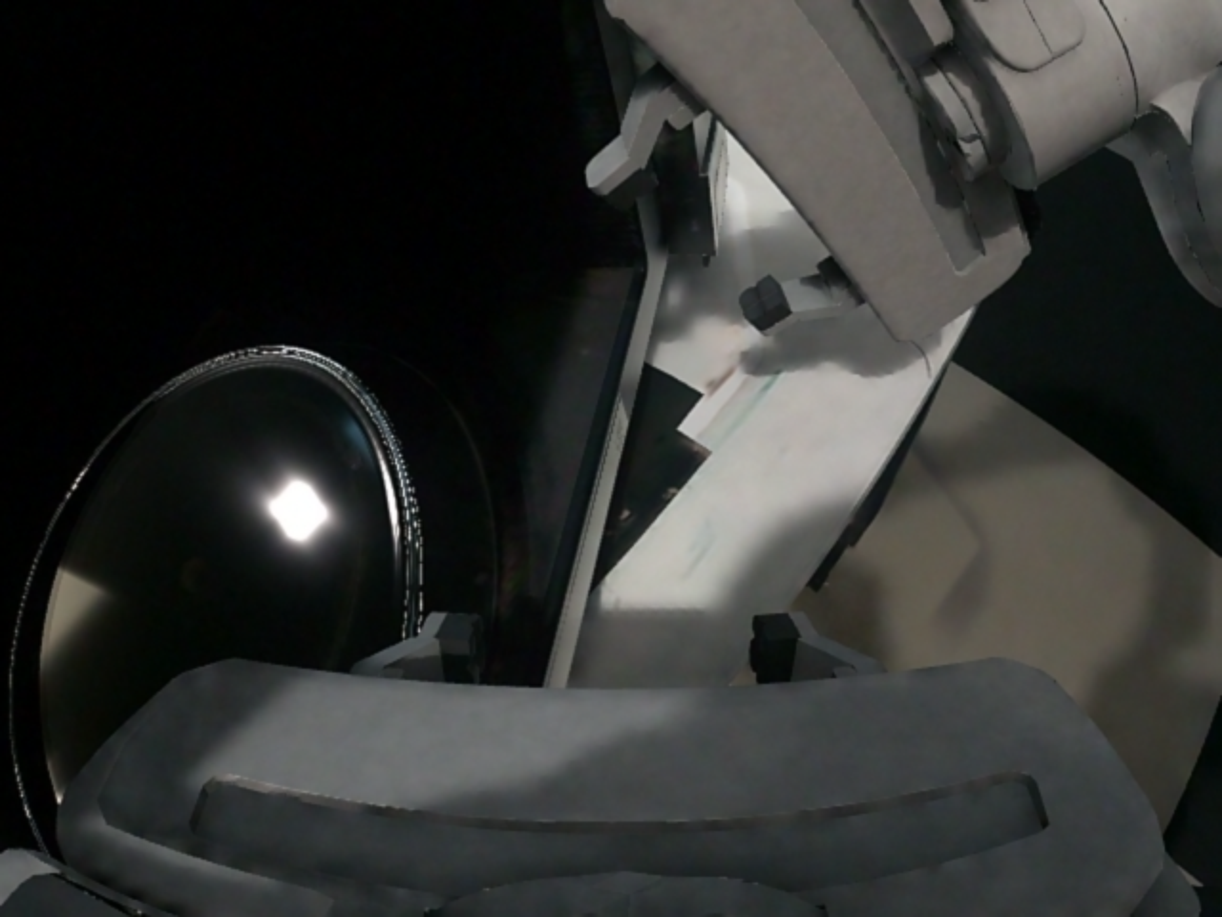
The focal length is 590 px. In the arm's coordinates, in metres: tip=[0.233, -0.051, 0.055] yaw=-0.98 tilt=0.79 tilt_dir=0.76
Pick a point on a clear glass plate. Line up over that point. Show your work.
Clear glass plate: at (279, 491)
Where the gripper would land: (655, 686)
Gap right in the picture: about -0.187 m
Gap up in the picture: about 0.087 m
Picture right, in the arm's axes = (cos(yaw), sin(yaw)) = (cos(-0.98), sin(-0.98)) = (0.557, -0.830)
Picture up, in the arm's axes = (-sin(yaw), cos(yaw)) = (0.830, 0.557)
Move = gap right * picture right + gap up * picture up = -0.187 * (0.557, -0.830) + 0.087 * (0.830, 0.557) = (-0.032, 0.204) m
Goal = tip + move = (0.233, -0.051) + (-0.032, 0.204) = (0.201, 0.153) m
Length of the move = sqrt((-0.032)^2 + 0.204^2) = 0.206 m
Already lined up (within 0.02 m)? 0.206 >= 0.02, so no
